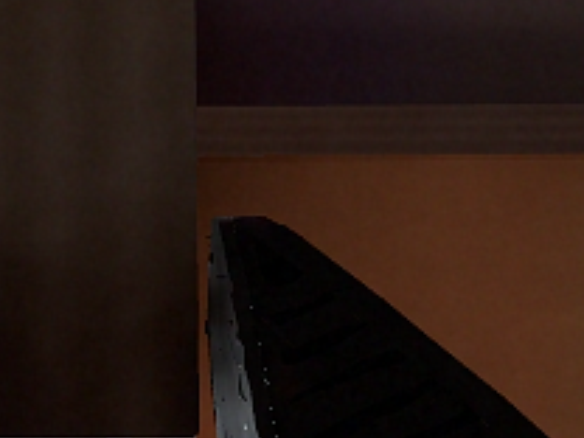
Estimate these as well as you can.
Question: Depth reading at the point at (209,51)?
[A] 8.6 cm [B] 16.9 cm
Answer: B

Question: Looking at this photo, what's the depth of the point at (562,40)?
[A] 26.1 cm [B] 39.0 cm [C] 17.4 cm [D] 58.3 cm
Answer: C

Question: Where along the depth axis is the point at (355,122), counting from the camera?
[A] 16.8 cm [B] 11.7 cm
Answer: A

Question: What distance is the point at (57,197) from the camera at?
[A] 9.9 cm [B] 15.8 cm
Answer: A

